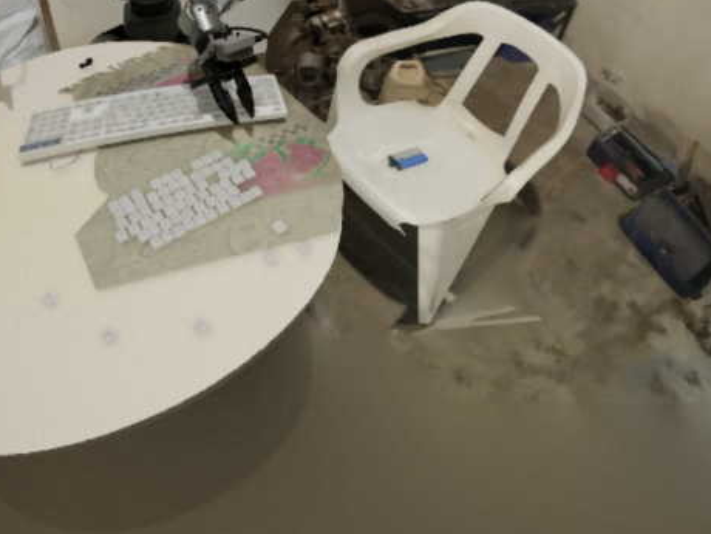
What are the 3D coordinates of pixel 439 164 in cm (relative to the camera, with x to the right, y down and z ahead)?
(21.8, -26.6, 129.2)

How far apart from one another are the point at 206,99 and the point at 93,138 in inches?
7.75

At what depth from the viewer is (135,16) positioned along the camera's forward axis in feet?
3.080

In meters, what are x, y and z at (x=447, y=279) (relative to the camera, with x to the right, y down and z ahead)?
(0.236, 0.031, 1.289)

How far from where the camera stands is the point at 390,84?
1801 millimetres

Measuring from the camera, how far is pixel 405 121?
1.421 metres

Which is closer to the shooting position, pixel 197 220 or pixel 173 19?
pixel 197 220

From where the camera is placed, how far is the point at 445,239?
1.179 m

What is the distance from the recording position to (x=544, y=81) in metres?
1.192

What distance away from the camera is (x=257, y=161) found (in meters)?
0.740

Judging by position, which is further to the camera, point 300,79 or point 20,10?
point 300,79

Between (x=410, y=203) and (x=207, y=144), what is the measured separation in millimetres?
553

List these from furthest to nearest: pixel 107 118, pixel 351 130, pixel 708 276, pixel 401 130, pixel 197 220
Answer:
pixel 708 276, pixel 401 130, pixel 351 130, pixel 107 118, pixel 197 220

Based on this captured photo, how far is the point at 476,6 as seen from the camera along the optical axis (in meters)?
1.256

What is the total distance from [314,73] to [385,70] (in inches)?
14.11

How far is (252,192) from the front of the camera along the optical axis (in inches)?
27.45

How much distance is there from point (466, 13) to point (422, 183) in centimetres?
52.4
